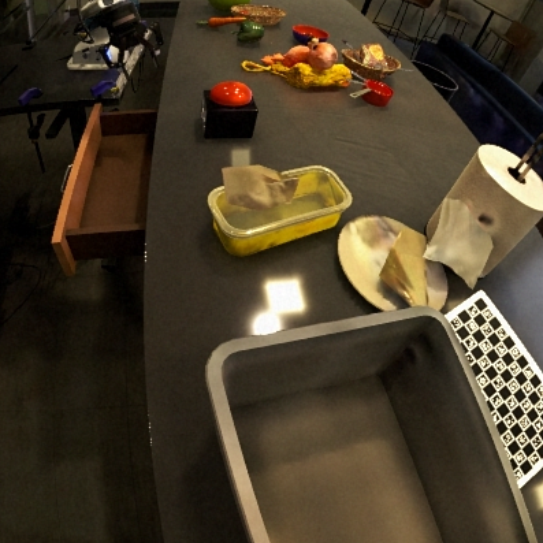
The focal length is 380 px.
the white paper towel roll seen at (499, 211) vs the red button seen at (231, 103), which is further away red button
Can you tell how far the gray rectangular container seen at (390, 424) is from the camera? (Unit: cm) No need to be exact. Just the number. 48
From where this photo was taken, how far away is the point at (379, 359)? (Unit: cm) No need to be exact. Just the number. 47
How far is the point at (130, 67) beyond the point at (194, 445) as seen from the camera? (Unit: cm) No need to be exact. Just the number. 64
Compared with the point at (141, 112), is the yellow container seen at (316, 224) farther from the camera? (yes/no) No
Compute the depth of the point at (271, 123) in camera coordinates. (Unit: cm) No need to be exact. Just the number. 86
